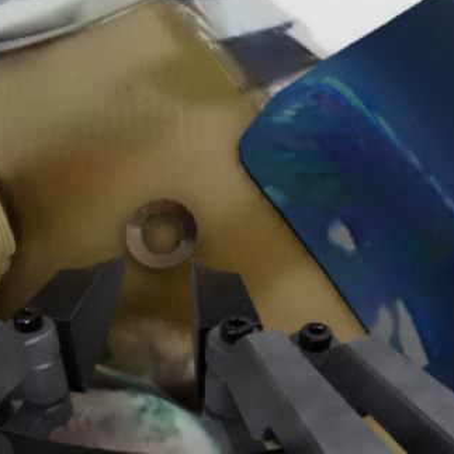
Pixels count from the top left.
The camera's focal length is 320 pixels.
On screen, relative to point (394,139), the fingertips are lower.
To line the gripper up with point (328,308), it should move 3 inches right and 1 inch down.
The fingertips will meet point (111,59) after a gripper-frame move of 1 inch left, 4 inches up and 3 inches forward.
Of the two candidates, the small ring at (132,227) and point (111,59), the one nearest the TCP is the small ring at (132,227).
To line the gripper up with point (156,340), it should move 0 inches left and 2 inches down.
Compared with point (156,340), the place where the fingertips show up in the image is higher.
